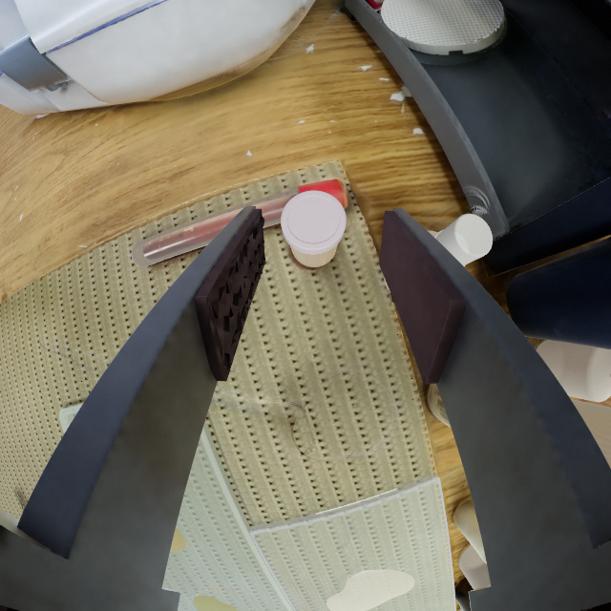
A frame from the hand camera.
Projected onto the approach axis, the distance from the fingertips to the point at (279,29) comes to 0.086 metres.
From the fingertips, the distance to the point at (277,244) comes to 0.047 metres.
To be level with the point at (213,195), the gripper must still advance 0.055 metres.
